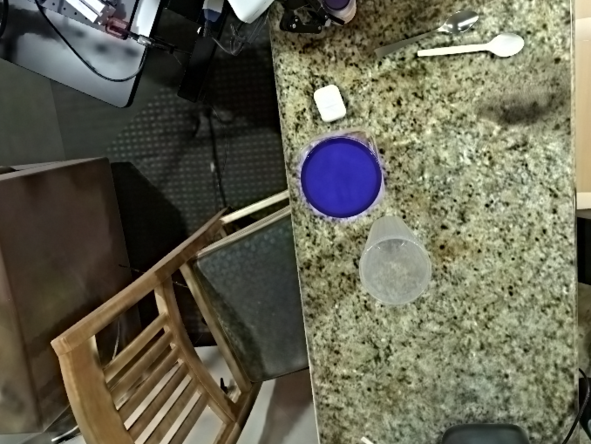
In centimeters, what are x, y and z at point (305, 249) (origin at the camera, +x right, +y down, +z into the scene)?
(2.3, 4.6, 88.1)

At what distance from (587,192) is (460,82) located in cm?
35.0

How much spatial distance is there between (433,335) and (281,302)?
473mm

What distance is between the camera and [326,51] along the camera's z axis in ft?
2.580

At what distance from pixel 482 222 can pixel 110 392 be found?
789mm

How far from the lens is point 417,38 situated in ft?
2.454

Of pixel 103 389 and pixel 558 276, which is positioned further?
pixel 103 389

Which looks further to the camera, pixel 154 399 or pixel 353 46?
pixel 154 399

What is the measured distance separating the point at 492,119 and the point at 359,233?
0.301 meters

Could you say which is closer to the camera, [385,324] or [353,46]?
[353,46]

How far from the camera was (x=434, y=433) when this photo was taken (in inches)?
36.97

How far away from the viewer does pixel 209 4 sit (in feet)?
2.119

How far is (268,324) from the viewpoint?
1.288 m

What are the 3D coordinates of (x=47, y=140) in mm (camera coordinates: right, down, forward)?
(-948, -324, 1950)

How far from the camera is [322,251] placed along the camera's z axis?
87.8cm

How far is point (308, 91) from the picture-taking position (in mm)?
808

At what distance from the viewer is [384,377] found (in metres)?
0.924

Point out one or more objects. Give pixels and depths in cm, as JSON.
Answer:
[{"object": "clear plastic container", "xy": [400, 269], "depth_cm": 78.6}, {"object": "wooden chair", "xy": [250, 264], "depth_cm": 126.2}]
